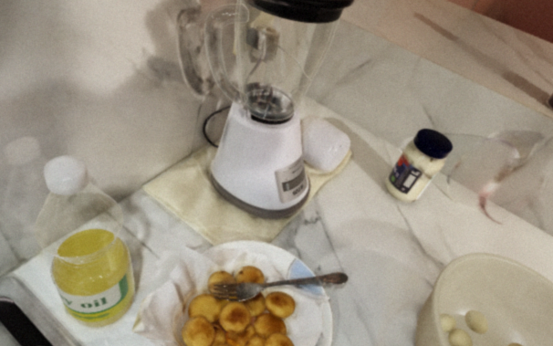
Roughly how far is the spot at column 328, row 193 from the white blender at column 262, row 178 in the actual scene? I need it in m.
0.174 metres

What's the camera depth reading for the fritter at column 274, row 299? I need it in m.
0.486 metres

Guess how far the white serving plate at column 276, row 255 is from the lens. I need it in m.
0.520 metres

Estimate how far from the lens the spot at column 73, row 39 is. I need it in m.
0.367 metres

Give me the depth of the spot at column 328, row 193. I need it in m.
0.689 metres

